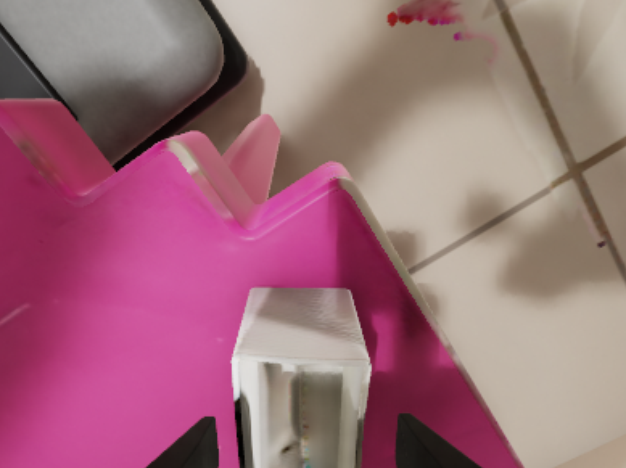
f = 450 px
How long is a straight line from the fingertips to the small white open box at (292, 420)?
About 46 mm
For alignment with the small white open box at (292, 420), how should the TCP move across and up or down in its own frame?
4 mm to the left, 27 mm down
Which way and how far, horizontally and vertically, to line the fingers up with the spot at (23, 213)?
84 mm to the left, 47 mm up
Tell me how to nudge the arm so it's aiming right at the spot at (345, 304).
12 mm to the right, 23 mm up
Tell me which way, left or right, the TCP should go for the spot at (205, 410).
Left
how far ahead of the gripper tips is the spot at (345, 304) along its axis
About 27 mm
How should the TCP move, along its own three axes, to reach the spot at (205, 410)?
35 mm to the left, 25 mm down, 41 mm forward
